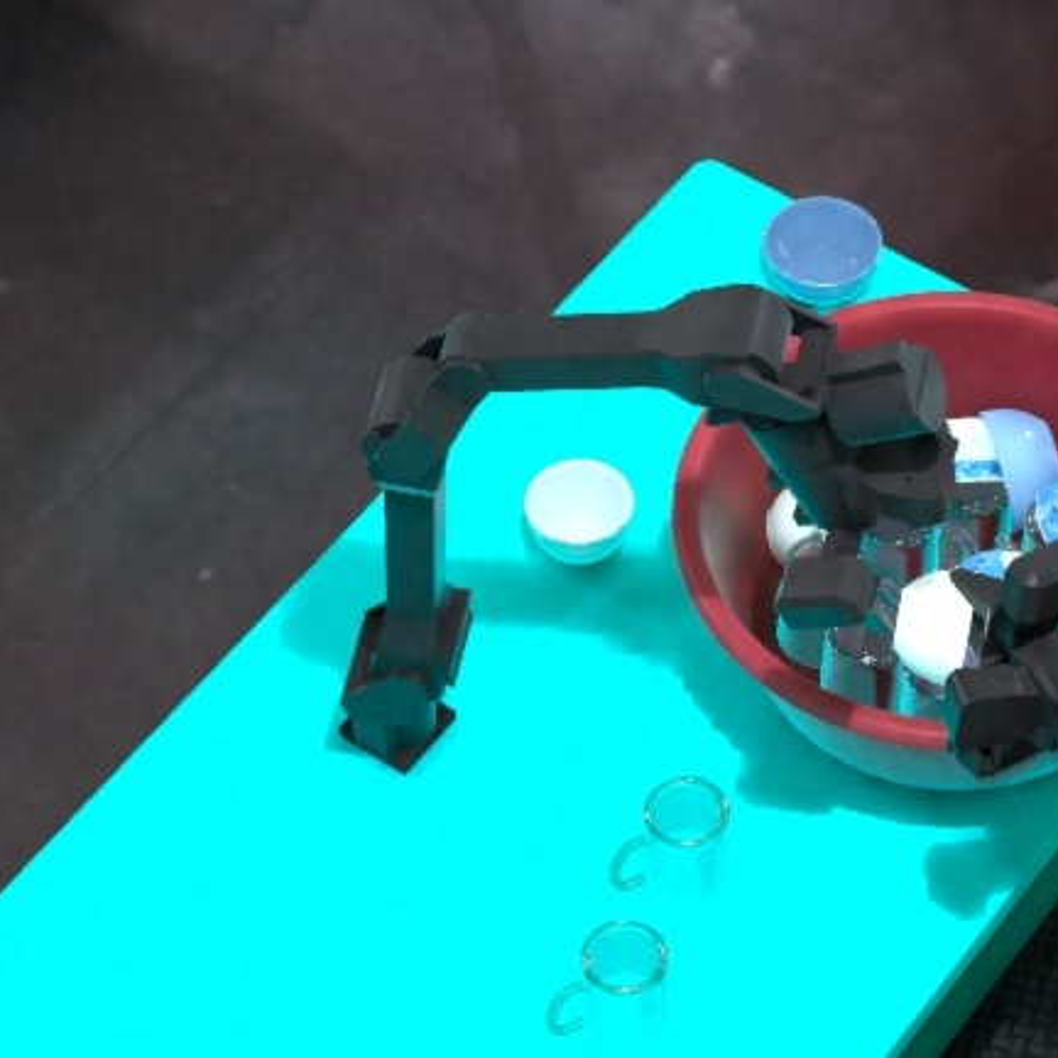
Tell me the distance from the viewpoint to the clear glass mug at (635,1015).
Options: 200 centimeters | 285 centimeters
Answer:
285 centimeters
depth of the white bowl at (931,655)
Options: 279 centimeters | 195 centimeters
Answer:
279 centimeters
Say the depth of the light blue bowl at (814,241).
Options: 334 centimeters | 611 centimeters | 1118 centimeters
Answer:
334 centimeters
